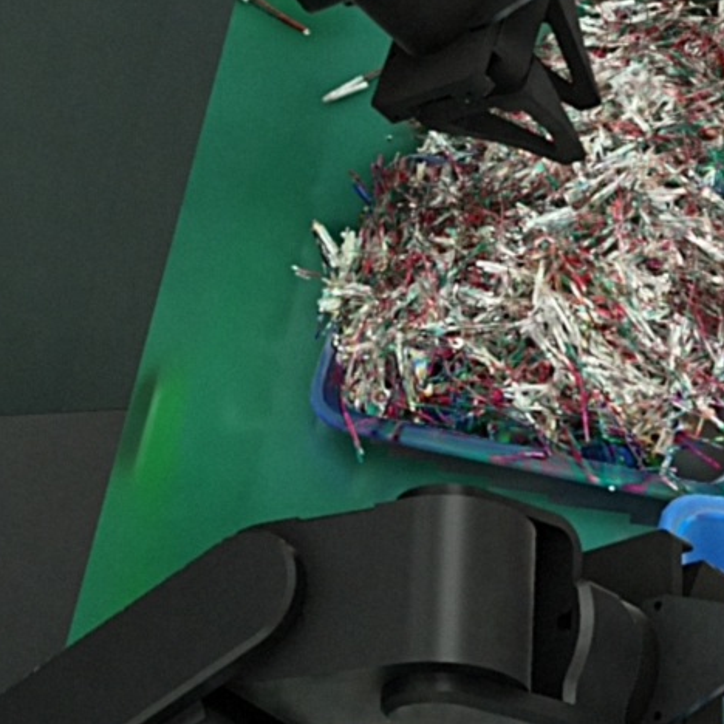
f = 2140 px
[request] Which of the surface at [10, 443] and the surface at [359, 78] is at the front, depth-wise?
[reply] surface at [359, 78]
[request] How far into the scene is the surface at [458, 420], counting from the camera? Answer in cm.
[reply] 102.2
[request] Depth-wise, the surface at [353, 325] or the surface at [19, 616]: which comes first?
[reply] surface at [353, 325]
